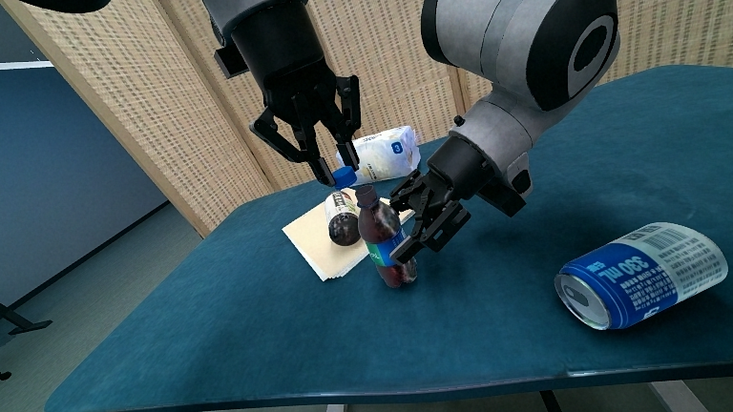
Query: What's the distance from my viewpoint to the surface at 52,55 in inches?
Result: about 25 in
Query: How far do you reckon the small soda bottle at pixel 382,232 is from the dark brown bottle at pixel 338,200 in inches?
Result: about 9 in
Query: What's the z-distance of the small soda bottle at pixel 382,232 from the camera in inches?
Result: about 13 in
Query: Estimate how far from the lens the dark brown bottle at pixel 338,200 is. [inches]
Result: about 21 in
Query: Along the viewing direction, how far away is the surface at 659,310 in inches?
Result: about 8 in
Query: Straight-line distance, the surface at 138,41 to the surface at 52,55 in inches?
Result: about 11 in
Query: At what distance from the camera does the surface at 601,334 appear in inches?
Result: about 9 in
